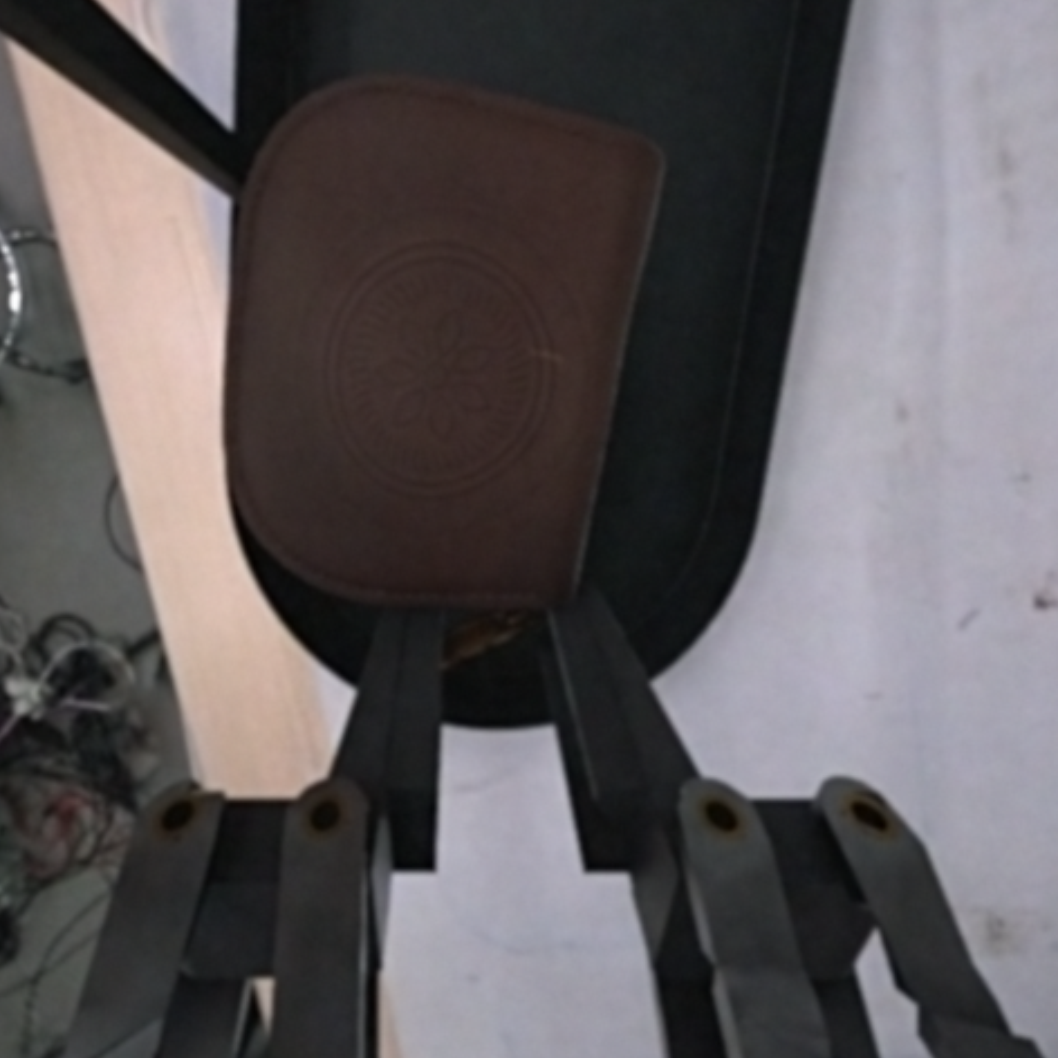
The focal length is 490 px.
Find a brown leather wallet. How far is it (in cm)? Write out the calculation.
Pixel: (444, 339)
Endpoints: (364, 602), (473, 87)
Size in pixels = √((473 − 364)² + (602 − 87)²) = 526 px
Physical size ≈ 10.7 cm
Depth = focal length × physical size / size in pixels = 490 × 10.7 / 526 = 10.0 cm
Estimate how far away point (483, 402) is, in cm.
10.1
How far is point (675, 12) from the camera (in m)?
0.144
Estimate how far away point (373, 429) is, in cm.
10.4
